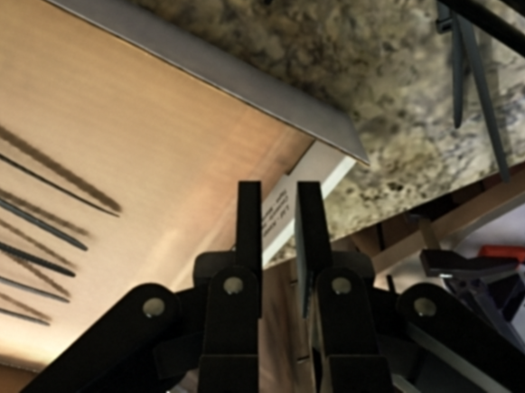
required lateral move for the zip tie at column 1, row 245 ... left
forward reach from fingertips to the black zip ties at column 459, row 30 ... 3.3 inches
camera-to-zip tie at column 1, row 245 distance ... 11.0 inches
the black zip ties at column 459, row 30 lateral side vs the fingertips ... right
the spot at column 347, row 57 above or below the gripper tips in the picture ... above
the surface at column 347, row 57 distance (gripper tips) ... 3.7 inches
